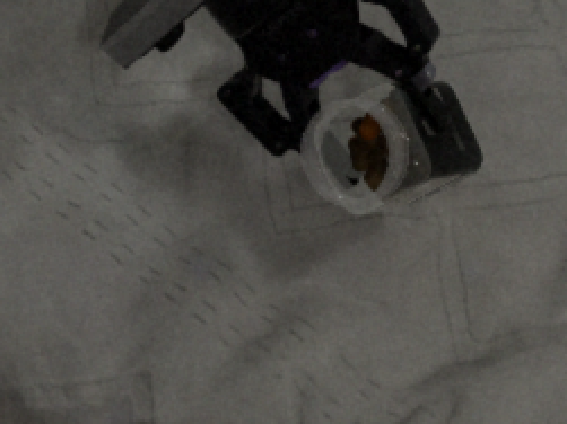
Depth of the spot at pixel 272,341 from the viewer? Answer in a sentence.
The depth of the spot at pixel 272,341 is 74.5cm.
Depth of the spot at pixel 256,3 from the viewer? Answer in a sentence.
The depth of the spot at pixel 256,3 is 64.8cm.
Depth of the spot at pixel 303,86 from the viewer? Answer in a sentence.
The depth of the spot at pixel 303,86 is 69.1cm.
Depth of the jar at 446,165 from the viewer? Answer in a sentence.
The depth of the jar at 446,165 is 67.4cm.
Depth of the spot at pixel 152,10 from the viewer? Answer in a sentence.
The depth of the spot at pixel 152,10 is 60.2cm.
Depth of the spot at pixel 251,113 from the viewer? Answer in a sentence.
The depth of the spot at pixel 251,113 is 70.9cm.
